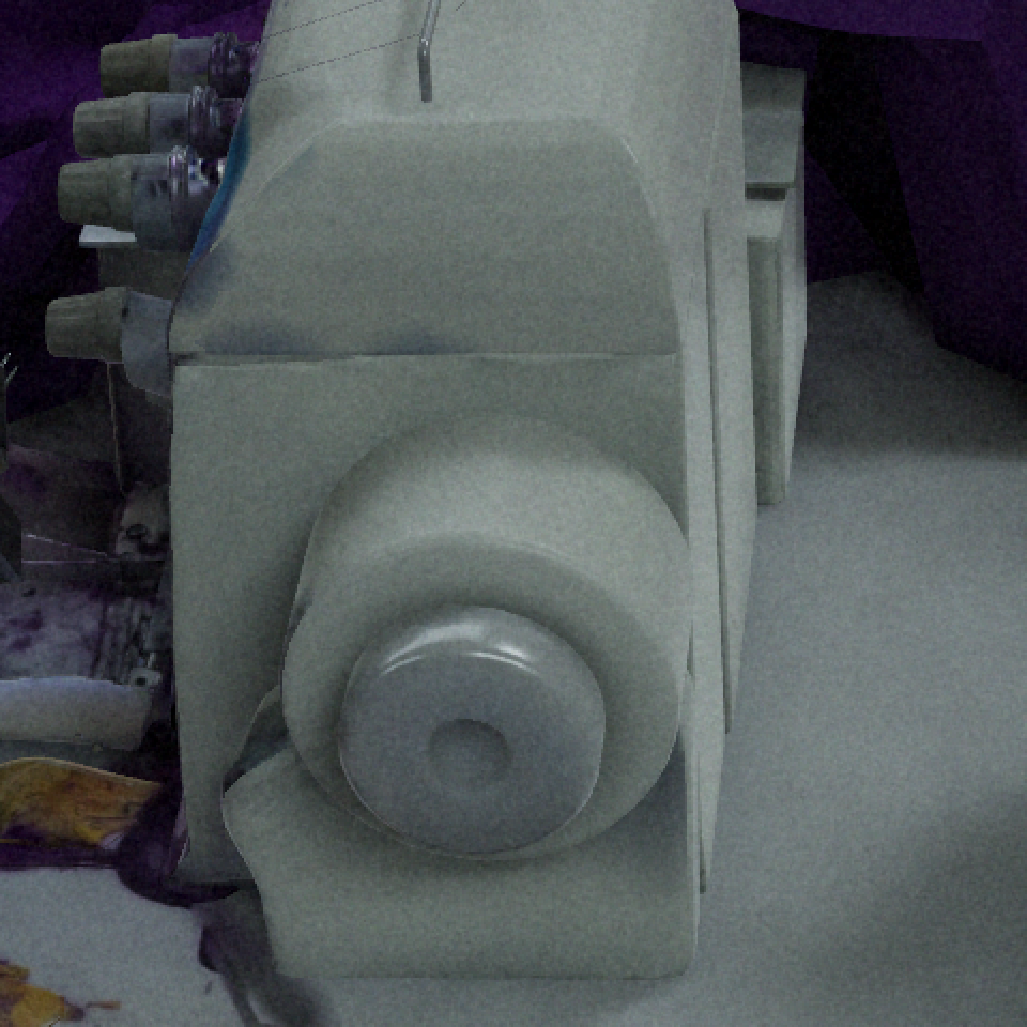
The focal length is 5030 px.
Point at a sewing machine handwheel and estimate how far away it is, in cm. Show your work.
Pixel: (506, 711)
Opposite edges: (340, 711), (603, 748)
Size in the image = sqrt((603 - 340)^2 + (748 - 711)^2) = 266 px
Physical size ≈ 6.6 cm
Depth = focal length * physical size / size in the image = 5030 * 6.6 / 266 = 124.8 cm
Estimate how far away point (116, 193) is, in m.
1.344
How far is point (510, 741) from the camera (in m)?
1.247
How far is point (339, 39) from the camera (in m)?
1.314
